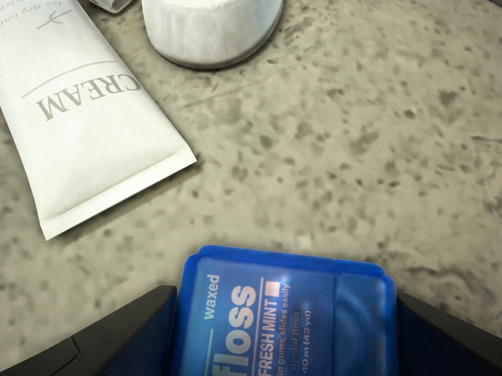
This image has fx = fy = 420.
1. what move, relative to the hand itself, reaches the white tube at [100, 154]
Left: 0.048 m, up: 0.037 m and forward: 0.019 m.
2. For the surface at [44, 75], what's the left/right correction for the gripper?
Left: 0.064 m.
3. What is the forward (approach-axis) distance from the jaw tips to the surface at [44, 75]?
0.026 m.
4. How much more must the gripper move forward for its fingers to be level with the surface at [421, 82]?
0.057 m.
5. How far left/right, up/down and in/out from the fingertips is the surface at [494, 311]?
Right: 0.060 m, down: 0.005 m and forward: 0.007 m.
6. Check: the surface at [421, 82] lies to the left of the end effector? Yes or no?
No.
